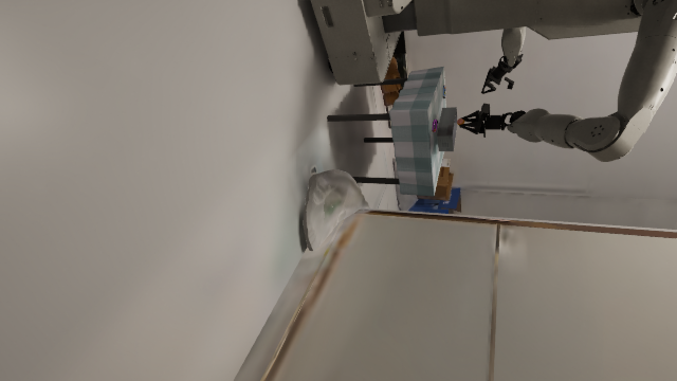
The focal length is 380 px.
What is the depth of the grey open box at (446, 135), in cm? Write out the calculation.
True size ≈ 20.6 cm
Edges: (446, 107), (446, 151)
Apparent size = 151 - 107 = 44 px
Distance = focal length × true size / apparent size = 380 × 20.6 / 44 = 177.9 cm
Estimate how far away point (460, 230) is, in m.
1.441
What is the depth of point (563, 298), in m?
1.132
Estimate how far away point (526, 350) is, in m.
1.031
